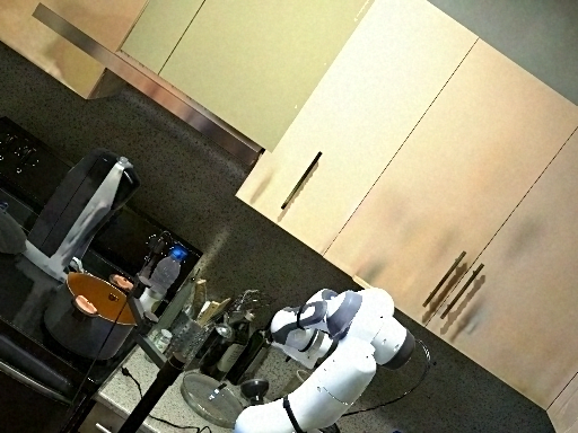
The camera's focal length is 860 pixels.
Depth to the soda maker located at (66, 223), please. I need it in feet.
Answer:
From the look of it, the soda maker located at (66, 223) is 8.5 feet from the camera.
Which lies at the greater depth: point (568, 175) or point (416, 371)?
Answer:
As for point (568, 175) and point (416, 371), the farther away is point (416, 371).
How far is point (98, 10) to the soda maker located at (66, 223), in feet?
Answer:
The segment joining point (98, 10) and the soda maker located at (66, 223) has a length of 2.1 feet.
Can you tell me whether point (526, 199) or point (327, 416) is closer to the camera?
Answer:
Of point (526, 199) and point (327, 416), nearest the camera position is point (327, 416).
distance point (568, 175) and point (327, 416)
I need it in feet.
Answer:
Going straight from point (568, 175) to point (327, 416) covers 3.4 feet.
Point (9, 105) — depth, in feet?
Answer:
Looking through the camera, point (9, 105) is about 9.3 feet away.
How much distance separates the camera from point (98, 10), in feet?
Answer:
From where the picture was taken, point (98, 10) is about 8.0 feet away.
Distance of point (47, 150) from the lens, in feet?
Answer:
Measured from the camera, point (47, 150) is 9.0 feet away.
